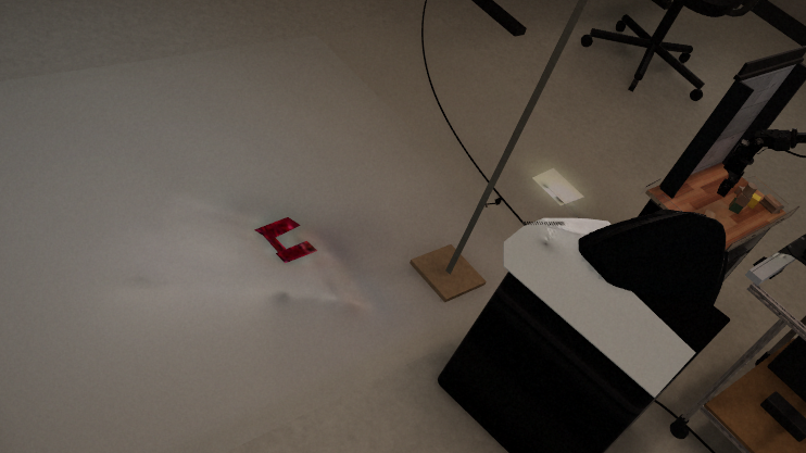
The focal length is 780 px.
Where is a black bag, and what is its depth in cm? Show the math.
Pixel: (643, 262)
Opposite edges: (578, 240), (727, 261)
Size in pixels = √((727 − 578)² + (261 − 240)²) = 150 px
Actual size ≈ 36.1 cm
Distance from the camera = focal length × actual size / size in pixels = 780 × 36.1 / 150 = 187.7 cm
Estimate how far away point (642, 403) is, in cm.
173.0
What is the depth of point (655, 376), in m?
1.723
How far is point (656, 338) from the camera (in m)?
1.809
